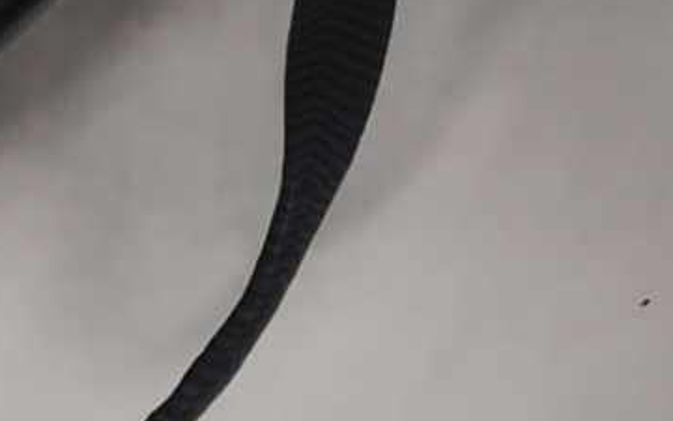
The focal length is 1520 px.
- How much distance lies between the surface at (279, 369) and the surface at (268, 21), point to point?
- Somewhere around 84 mm.
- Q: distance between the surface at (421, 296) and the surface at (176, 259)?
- Somewhere around 62 mm.
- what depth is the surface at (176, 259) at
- Somewhere near 362 mm.
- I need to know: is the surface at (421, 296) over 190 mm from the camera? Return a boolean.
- True
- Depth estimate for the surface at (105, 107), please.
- It's 359 mm away.
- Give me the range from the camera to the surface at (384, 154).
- Somewhere near 375 mm.
